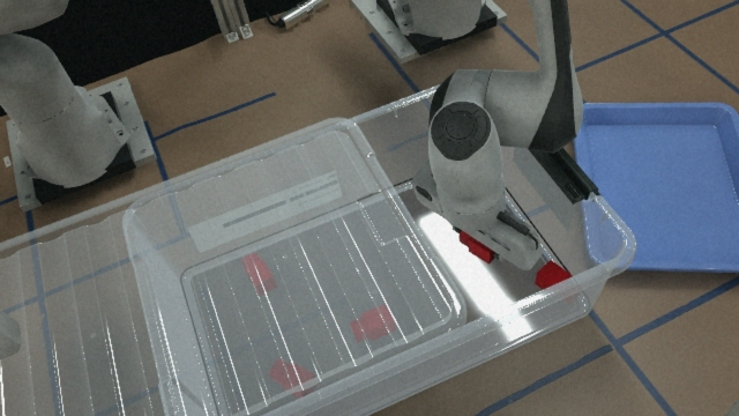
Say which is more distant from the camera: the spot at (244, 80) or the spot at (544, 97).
The spot at (244, 80)
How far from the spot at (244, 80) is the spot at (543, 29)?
72.2cm
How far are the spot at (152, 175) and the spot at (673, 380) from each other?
89.6cm
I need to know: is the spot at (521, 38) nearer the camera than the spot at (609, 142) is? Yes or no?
No
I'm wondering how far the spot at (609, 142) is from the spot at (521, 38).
31.2cm
